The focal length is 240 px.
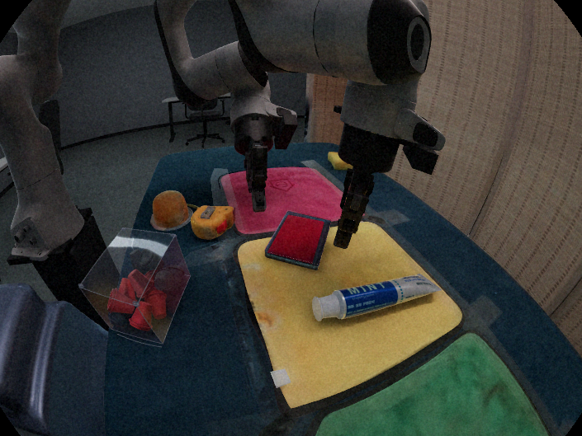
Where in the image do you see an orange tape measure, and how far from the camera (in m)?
(213, 216), 0.396 m

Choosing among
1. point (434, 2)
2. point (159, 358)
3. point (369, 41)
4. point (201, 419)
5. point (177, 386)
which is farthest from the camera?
point (434, 2)

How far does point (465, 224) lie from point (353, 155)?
2.720ft

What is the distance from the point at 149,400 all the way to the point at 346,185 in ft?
1.138

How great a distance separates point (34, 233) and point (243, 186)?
49.9cm

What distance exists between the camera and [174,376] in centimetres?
19.5

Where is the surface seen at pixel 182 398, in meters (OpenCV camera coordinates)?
(-0.113, 0.184, 0.175)

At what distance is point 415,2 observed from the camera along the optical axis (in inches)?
5.75

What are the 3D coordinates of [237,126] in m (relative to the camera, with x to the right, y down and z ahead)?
(-0.100, -0.172, 0.416)

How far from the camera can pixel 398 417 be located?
165 millimetres

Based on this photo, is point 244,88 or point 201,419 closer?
point 201,419

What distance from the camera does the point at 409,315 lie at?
0.281m

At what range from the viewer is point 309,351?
237 mm

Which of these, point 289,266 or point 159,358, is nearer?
point 159,358

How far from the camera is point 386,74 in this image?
14.9cm

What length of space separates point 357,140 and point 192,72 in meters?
0.328

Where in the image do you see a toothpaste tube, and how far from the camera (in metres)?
[354, 302], 0.259 metres

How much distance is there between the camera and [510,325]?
0.246m

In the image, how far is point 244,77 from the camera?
36.8cm

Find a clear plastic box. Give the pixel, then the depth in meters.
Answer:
(132, 296), 0.188 meters
